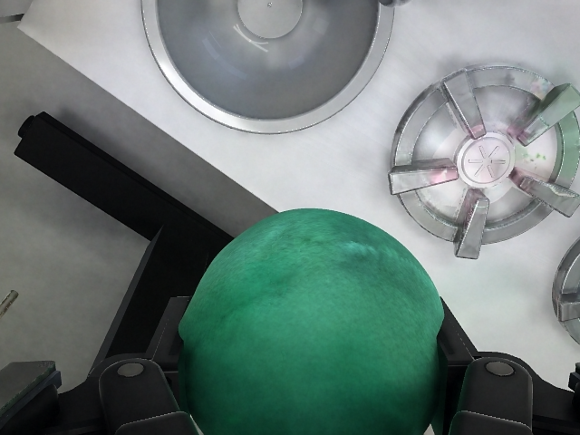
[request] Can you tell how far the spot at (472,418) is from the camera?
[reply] Close to 9.0 centimetres.
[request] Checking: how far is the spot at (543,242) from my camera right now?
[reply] Roughly 45.4 centimetres.
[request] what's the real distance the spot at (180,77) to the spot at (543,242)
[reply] Roughly 29.7 centimetres in a straight line.
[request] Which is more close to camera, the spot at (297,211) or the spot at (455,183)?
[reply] The spot at (297,211) is closer.
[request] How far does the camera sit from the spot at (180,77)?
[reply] Around 40.0 centimetres.
